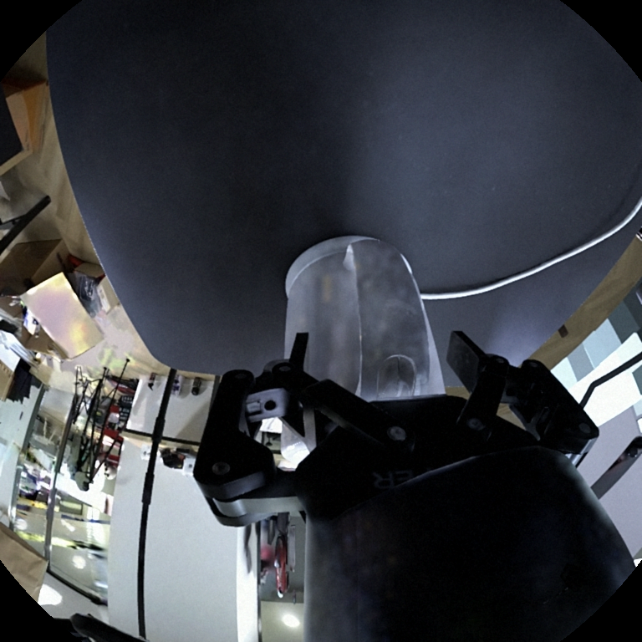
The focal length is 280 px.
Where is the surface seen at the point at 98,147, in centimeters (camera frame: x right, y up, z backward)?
(-19.4, 15.1, -14.9)

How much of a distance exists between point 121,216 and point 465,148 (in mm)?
316

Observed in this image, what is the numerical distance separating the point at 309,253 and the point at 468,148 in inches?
6.68

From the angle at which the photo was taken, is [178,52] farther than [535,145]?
No

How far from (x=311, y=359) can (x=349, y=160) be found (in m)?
0.150

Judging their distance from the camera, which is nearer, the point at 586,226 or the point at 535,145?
the point at 535,145

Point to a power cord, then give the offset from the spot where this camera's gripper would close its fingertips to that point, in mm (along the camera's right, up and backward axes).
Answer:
(527, 272), offset (210, 69, -90)

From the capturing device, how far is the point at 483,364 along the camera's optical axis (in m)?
0.121

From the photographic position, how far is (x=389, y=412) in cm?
9.0

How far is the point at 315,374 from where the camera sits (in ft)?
0.552

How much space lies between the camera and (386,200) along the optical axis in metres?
0.213

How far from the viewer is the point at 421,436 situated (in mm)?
77

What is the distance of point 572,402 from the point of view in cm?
7.5

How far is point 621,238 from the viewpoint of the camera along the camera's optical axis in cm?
20.1

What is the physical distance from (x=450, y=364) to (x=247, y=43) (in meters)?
0.249

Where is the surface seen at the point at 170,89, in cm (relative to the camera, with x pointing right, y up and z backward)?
(-10.9, 16.8, -12.8)

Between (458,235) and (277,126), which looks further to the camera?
(458,235)

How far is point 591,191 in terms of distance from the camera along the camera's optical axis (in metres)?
0.169
